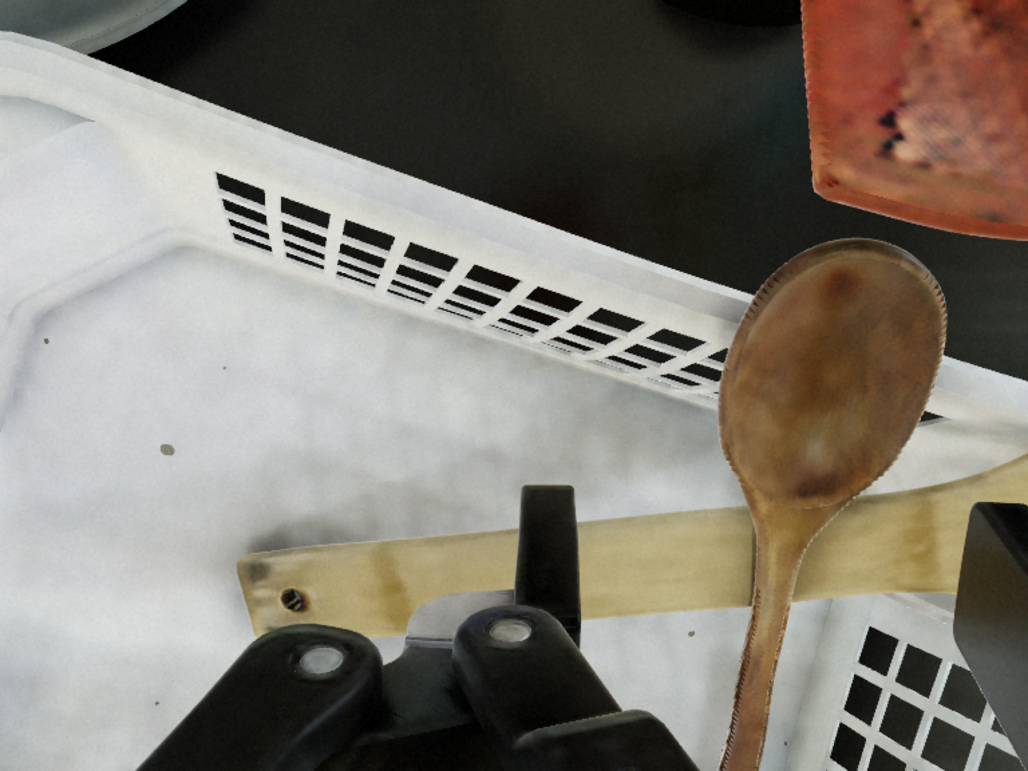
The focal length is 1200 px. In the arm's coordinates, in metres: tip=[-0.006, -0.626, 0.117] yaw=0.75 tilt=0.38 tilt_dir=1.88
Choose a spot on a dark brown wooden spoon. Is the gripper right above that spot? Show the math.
Dark brown wooden spoon: pixel (786, 431)
Going straight down, the gripper lands at: (551, 469)
Gap right in the image ~ 0.030 m
Gap up in the image ~ 0.015 m
Image right, in the arm's axes = (cos(yaw), sin(yaw)) = (cos(0.75), sin(0.75)) = (0.732, 0.682)
Image up, in the arm's axes = (-sin(yaw), cos(yaw)) = (-0.682, 0.732)
Move = gap right * image right + gap up * image up = 0.030 * (0.732, 0.682) + 0.015 * (-0.682, 0.732) = (0.012, 0.031) m
Target = tip + move = (-0.006, -0.626) + (0.012, 0.031) = (0.006, -0.595) m
Distance to move = sqrt(0.012**2 + 0.031**2) = 0.033 m
Lined up (within 0.02 m)? 0.033 >= 0.02, so no
